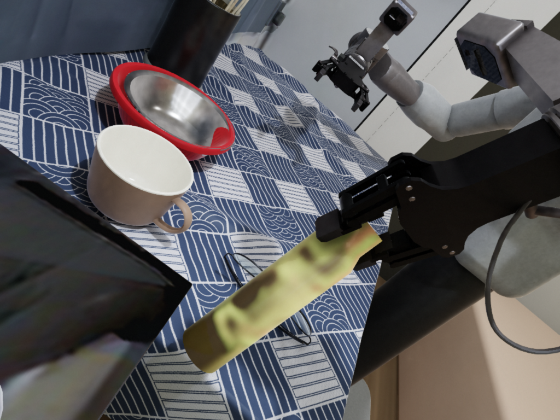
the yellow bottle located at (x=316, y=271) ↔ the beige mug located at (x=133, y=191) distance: 0.206 m
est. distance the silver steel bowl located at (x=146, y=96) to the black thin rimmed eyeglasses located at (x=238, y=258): 0.298 m
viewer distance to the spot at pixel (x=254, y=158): 0.713 m
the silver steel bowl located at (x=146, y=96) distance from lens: 0.590 m
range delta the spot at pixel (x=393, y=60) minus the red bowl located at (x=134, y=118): 0.382 m
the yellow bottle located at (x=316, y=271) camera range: 0.274 m
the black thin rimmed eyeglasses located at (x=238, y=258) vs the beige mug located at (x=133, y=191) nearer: The beige mug
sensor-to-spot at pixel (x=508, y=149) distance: 0.227 m
